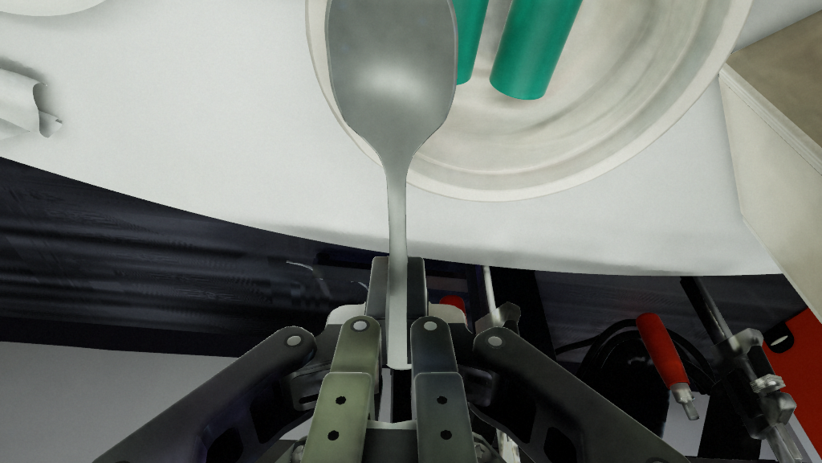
Q1. Left or right of the gripper: the green cylinder seen at (527, 67)? Answer in JSON.
A1. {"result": "right"}

Q2. If I want the jaws centered on the green cylinder seen at (527, 67) vertically in the wrist view, how far up or down do I go in centimetres? Answer in JSON. Positive means up.
A2. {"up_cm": 7.2}

Q3. Estimate how much forward motion is left before the fingertips come level with the green cylinder seen at (527, 67). Give it in centimetres. Answer in JSON.
A3. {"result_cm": 5.9}

